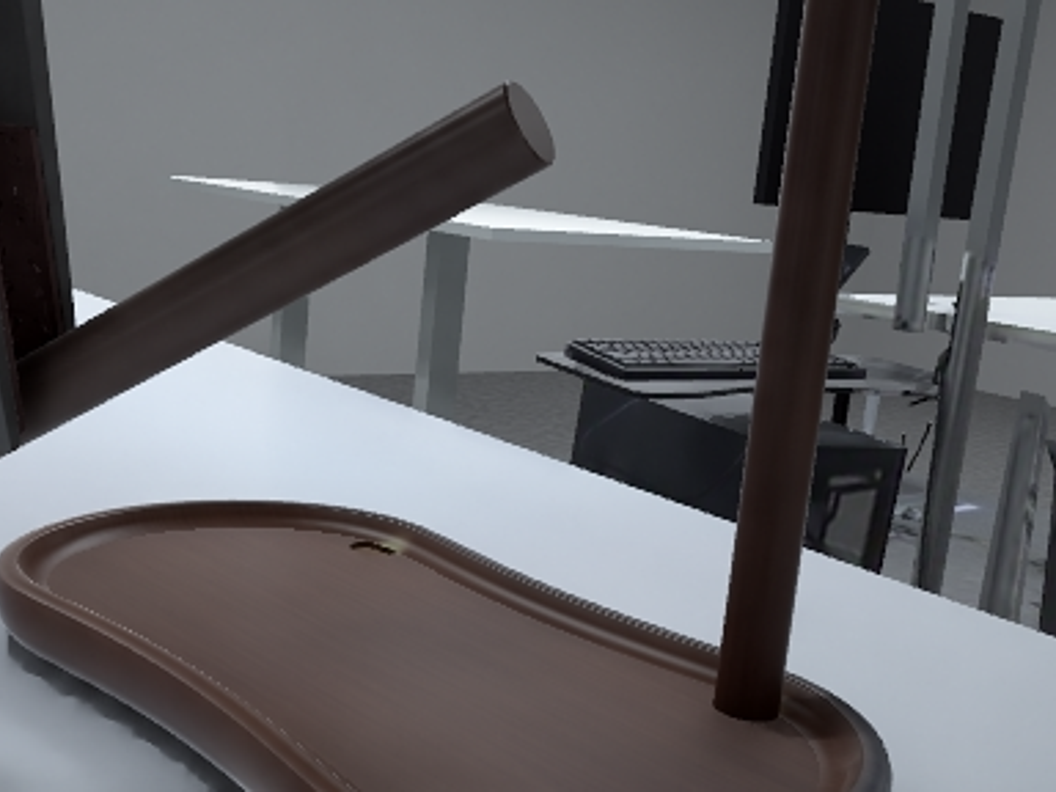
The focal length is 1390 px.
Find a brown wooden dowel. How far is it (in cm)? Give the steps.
Position in the image: (270, 248)
Edge pixels: (250, 225), (293, 302)
Apparent size = √((293 - 250)² + (302 - 225)²) = 88 px
Real size ≈ 1.5 cm
Distance from the camera = focal length × real size / apparent size = 1390 × 1.5 / 88 = 23.7 cm
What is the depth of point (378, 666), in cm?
32.3
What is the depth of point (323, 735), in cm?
28.3
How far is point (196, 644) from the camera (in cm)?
32.7
